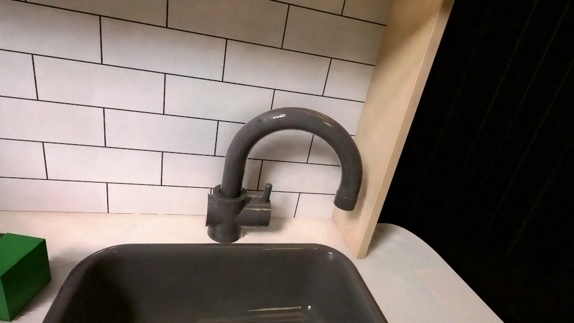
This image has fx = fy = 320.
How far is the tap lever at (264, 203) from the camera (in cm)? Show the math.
True span ≈ 4.5 cm
Opposite edges: (263, 227), (265, 183)
Apparent span = √((265 - 263)² + (227 - 183)²) = 44 px
Depth = focal length · true span / apparent span = 320 · 4.5 / 44 = 32.7 cm
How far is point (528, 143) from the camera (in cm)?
119.8
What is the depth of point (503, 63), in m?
1.115
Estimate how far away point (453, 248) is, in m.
1.380
